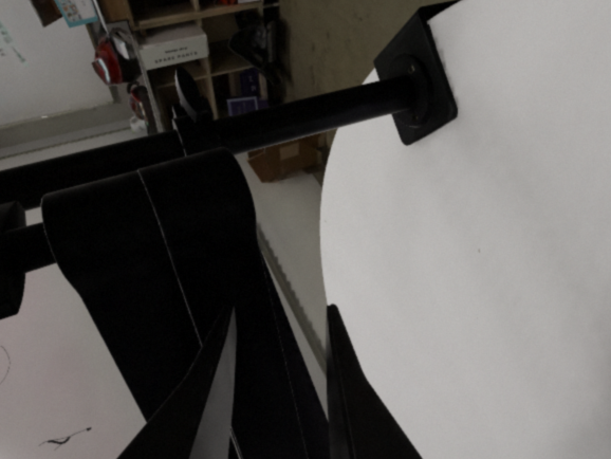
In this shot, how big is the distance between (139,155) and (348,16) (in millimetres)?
1715

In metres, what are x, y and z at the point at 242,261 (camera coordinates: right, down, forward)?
(-0.018, 0.009, 0.125)

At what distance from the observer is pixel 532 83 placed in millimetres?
251

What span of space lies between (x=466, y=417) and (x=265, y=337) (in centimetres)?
37.9

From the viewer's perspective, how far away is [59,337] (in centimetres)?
173.9

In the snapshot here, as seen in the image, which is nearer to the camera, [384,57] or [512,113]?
[512,113]

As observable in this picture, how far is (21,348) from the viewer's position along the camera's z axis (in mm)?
1707

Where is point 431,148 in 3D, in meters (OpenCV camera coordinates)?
(0.104, -0.067, 0.356)

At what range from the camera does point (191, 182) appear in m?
0.11

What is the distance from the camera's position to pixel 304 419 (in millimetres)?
246

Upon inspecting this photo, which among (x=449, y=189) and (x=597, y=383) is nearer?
(x=597, y=383)

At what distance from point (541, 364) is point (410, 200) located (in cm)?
17.3

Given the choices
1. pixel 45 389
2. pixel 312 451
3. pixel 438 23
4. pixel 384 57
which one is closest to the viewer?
pixel 312 451

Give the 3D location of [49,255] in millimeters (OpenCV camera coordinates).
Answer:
(-64, 6, 107)

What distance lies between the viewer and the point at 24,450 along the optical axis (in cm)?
146.7

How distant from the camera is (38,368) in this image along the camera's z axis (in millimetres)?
1654

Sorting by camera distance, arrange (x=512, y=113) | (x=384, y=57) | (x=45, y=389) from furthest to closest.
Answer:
(x=45, y=389), (x=384, y=57), (x=512, y=113)

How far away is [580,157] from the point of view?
0.24 m

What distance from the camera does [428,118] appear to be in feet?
1.11

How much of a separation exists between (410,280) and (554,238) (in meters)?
0.20

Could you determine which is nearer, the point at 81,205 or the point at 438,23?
the point at 81,205

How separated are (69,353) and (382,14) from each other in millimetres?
1750

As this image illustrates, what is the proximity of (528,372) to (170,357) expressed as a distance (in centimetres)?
29.8
